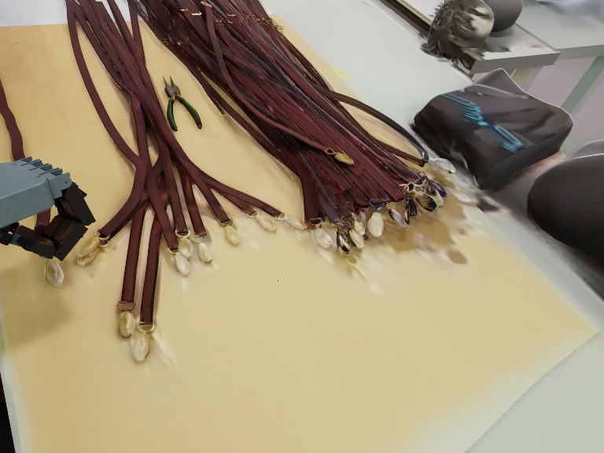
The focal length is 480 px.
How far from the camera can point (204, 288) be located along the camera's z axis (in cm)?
65.0

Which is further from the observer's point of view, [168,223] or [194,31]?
[194,31]

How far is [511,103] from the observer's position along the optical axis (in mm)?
1085

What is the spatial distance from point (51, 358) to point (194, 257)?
22.6 cm

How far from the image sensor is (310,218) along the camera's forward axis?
0.784 metres

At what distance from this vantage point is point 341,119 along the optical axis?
37.60 inches

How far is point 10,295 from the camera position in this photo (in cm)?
57.4

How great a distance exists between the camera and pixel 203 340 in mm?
597

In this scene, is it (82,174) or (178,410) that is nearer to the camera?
(178,410)

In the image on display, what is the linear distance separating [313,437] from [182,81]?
2.442 feet

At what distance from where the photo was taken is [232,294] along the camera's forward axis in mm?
654

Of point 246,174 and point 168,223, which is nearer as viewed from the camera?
point 168,223

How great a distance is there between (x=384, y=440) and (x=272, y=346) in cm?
17.1

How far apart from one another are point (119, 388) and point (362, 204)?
17.98 inches

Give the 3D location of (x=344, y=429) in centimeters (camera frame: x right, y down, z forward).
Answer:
(5.0, 23.8, 56.4)

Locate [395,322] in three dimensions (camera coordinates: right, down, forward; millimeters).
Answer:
(133, 136, 688)

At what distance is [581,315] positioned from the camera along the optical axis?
2.571 feet

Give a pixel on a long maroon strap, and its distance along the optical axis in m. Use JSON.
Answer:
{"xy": [17, 144], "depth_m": 0.735}
